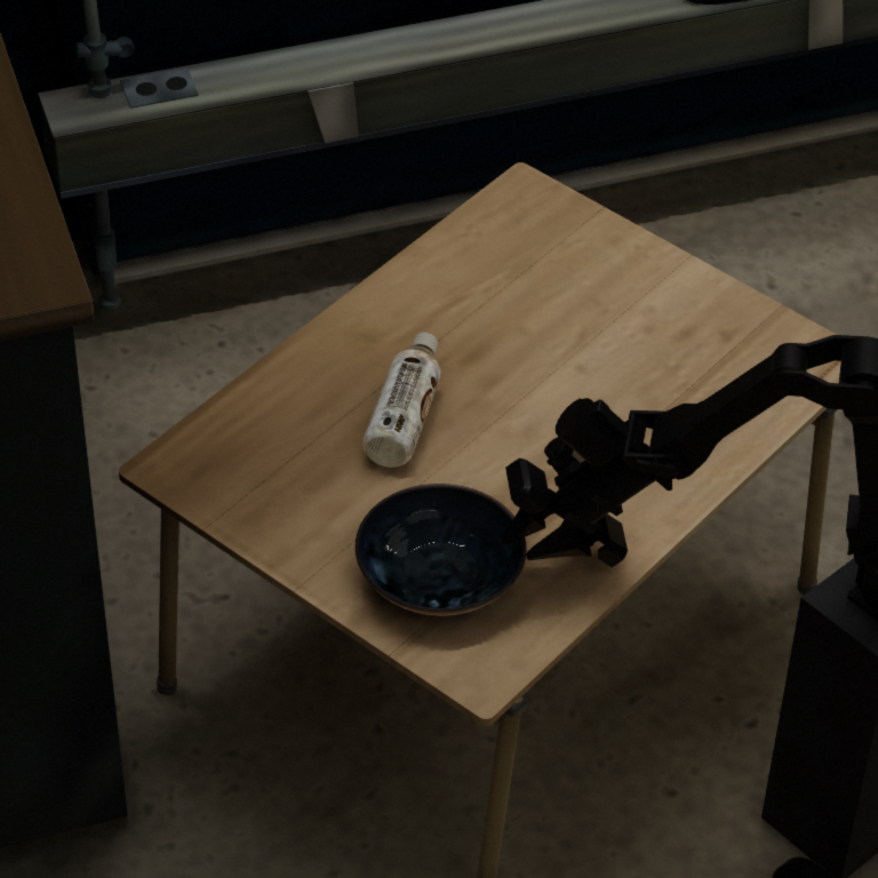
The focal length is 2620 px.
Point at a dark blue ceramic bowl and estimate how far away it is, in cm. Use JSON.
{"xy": [438, 567], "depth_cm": 317.1}
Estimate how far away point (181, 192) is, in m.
4.109
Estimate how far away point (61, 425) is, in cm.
292.2
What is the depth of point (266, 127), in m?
3.896
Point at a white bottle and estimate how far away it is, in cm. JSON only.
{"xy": [405, 389], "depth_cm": 330.3}
